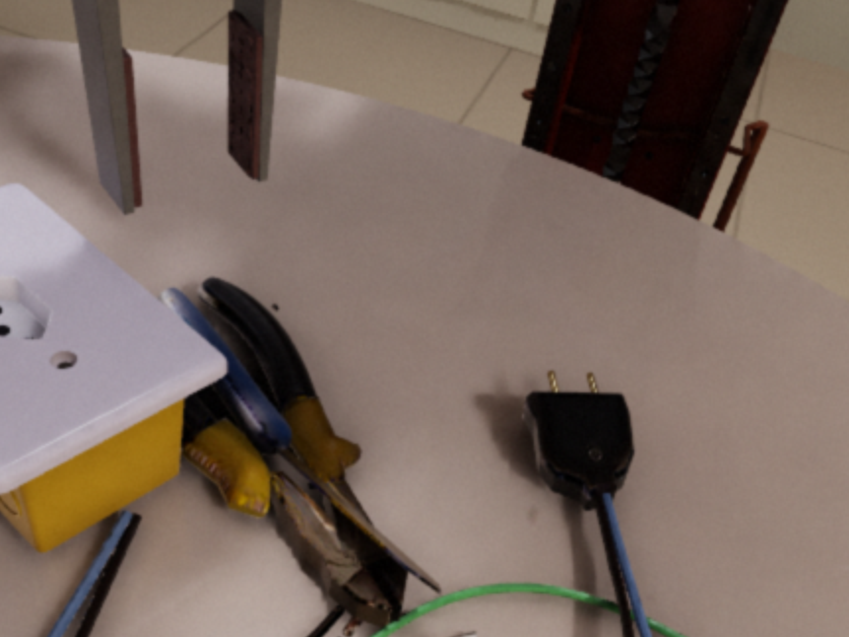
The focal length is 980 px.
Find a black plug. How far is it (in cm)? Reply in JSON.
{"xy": [587, 436], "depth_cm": 35.7}
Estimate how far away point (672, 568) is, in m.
0.350
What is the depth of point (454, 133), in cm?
54.0
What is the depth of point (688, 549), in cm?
35.8
